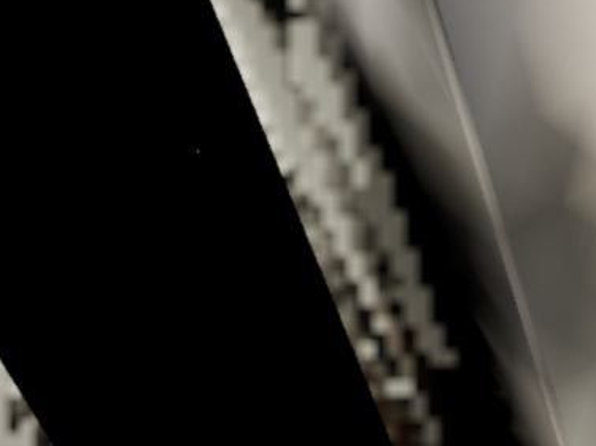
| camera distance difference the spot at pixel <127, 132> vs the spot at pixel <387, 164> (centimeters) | 61 |
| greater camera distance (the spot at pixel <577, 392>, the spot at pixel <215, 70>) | spot at pixel <215, 70> |
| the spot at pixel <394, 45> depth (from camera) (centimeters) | 178 |
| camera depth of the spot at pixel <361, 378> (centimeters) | 328 |
